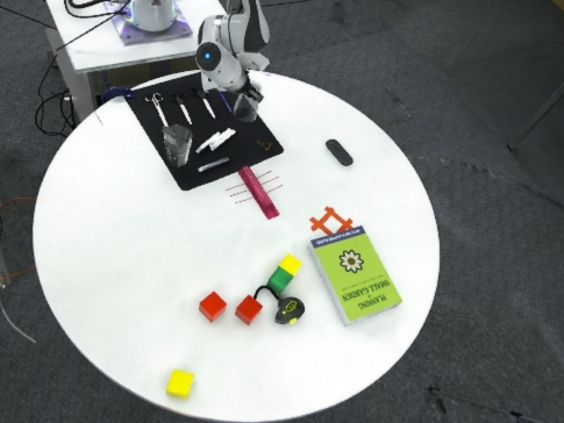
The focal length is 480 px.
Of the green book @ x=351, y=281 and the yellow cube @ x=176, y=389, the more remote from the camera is the green book.
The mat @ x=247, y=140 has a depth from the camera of 1.60 meters.
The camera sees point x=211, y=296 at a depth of 1.25 meters.
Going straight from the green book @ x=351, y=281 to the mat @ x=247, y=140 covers 0.59 meters.
